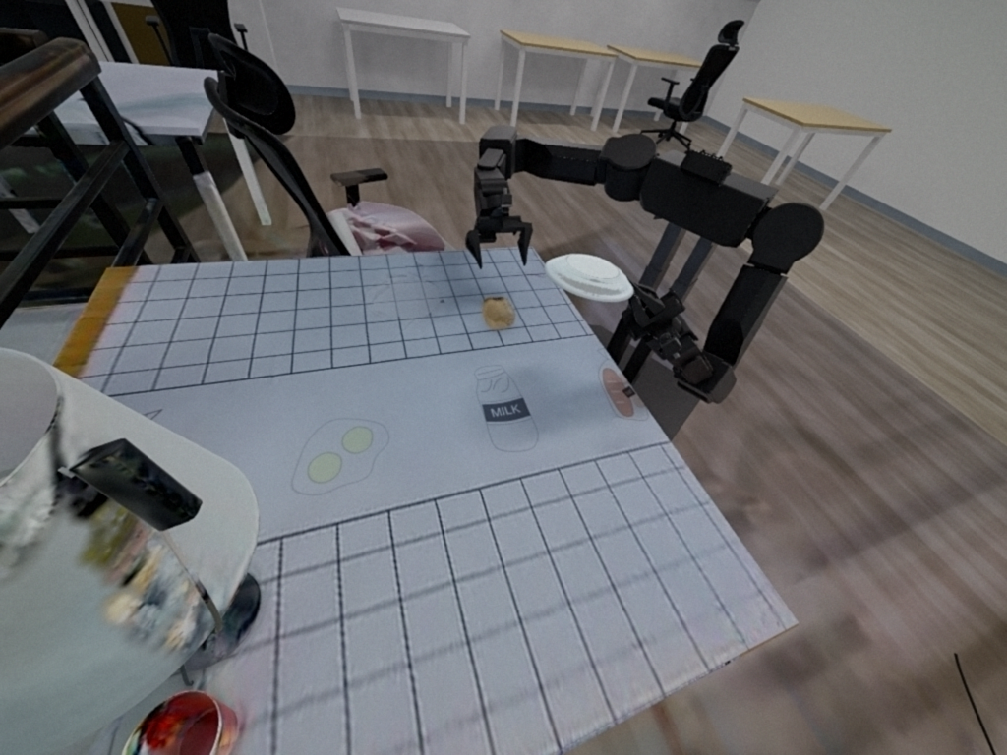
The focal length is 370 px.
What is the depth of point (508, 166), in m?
0.972
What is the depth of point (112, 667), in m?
0.218
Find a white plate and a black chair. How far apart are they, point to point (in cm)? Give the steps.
White plate: pixel (596, 277), depth ~ 58.6 cm
Black chair: pixel (247, 105), depth ~ 100.1 cm
Gap in the image plane ~ 102.3 cm
Depth gap = 100.1 - 58.6 = 41.5 cm
Total distance = sqrt(gap in the image plane**2 + depth gap**2) = sqrt(102.3**2 + 41.5**2) = 110.4 cm
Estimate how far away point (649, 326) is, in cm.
66.9
